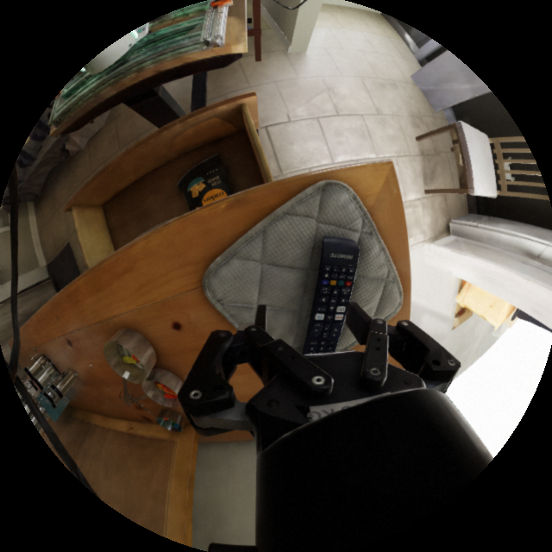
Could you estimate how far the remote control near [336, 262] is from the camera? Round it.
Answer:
roughly 0.19 m
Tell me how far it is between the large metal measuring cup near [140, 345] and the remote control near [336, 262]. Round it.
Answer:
roughly 0.29 m
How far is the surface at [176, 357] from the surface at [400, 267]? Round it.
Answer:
roughly 0.35 m
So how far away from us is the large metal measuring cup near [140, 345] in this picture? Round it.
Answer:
roughly 0.22 m
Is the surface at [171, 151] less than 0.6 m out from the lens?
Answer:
yes
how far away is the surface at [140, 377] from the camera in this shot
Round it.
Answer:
roughly 0.24 m
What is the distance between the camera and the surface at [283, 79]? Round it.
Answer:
roughly 0.76 m
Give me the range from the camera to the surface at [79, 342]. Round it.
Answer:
roughly 0.25 m
